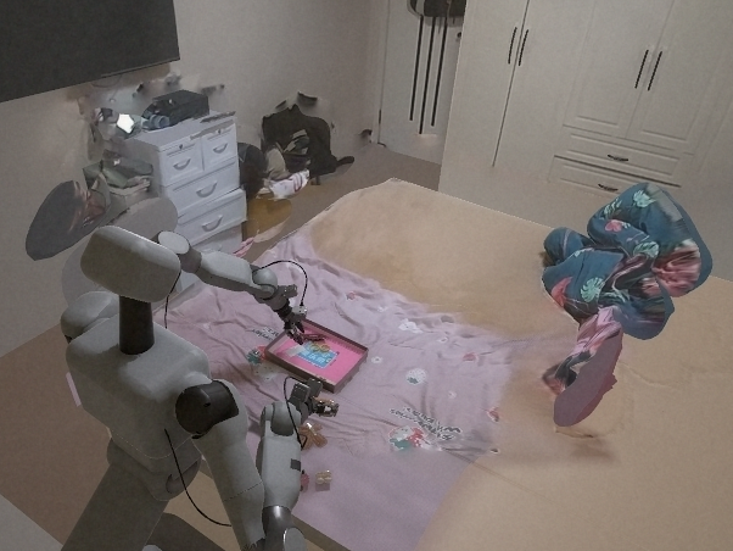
depth order the point at (130,458) vs the point at (264,294) - farther: the point at (264,294)
real distance the point at (264,294) to the shallow open box located at (279,340): 0.3m
camera-to-shallow open box located at (279,340) distance: 2.1m
estimated depth of the point at (175,533): 1.8m
the point at (245,543) distance from viewpoint: 1.1m
farthest of the point at (272,296) and the point at (245,482): the point at (272,296)
